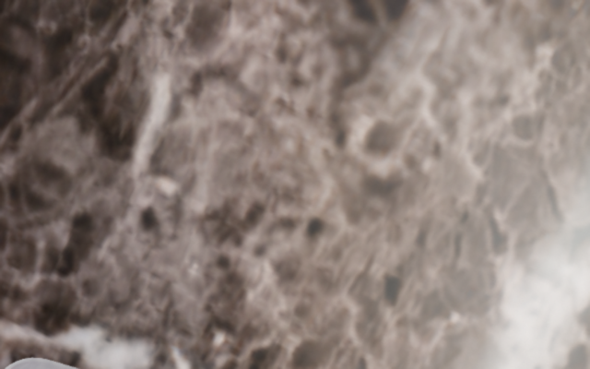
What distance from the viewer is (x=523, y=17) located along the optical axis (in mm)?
118

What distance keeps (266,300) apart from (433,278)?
3.0 centimetres

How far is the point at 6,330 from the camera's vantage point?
122mm

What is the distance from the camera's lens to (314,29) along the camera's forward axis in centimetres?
11.8

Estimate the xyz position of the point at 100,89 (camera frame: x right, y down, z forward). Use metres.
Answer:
(-0.034, -0.017, 0.119)

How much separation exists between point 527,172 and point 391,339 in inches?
1.49

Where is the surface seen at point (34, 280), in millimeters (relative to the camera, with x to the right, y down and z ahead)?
(-46, 17, 121)

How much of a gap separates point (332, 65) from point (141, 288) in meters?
0.051

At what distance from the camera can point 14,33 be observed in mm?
119

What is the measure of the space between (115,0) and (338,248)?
0.058 meters

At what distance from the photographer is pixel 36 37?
0.119 metres

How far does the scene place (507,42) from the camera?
118 millimetres

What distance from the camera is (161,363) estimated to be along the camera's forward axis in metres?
0.122

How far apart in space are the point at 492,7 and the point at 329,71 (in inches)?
1.18

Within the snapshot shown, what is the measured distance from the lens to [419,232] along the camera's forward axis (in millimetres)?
120

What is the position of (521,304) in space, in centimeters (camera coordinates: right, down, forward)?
(4.0, 2.1, 12.1)

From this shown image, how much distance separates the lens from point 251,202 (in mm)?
120
